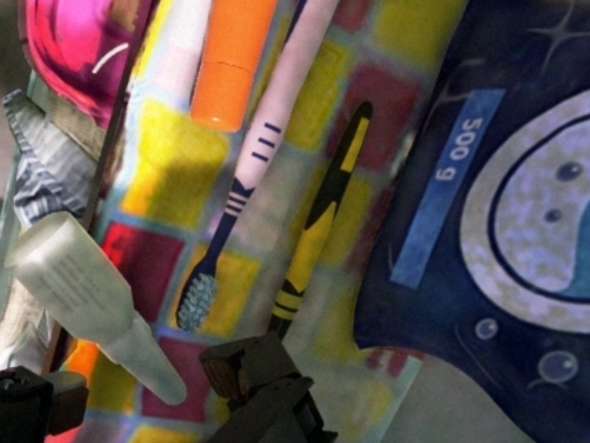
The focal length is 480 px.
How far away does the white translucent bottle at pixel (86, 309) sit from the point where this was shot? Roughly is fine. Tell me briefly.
0.17m from the camera.

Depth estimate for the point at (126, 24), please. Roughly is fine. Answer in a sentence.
It's about 0.37m away.

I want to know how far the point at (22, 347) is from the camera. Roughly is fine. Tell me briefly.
0.40m from the camera.

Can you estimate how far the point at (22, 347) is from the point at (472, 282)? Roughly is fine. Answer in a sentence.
The distance is about 0.39m.

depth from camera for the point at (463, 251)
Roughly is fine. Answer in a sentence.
It's 0.23m away.

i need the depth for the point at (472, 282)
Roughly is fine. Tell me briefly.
About 0.22m from the camera.

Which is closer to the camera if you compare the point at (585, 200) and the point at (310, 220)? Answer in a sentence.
Pretty sure it's the point at (585, 200).

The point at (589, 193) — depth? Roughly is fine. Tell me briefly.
Roughly 0.21m.

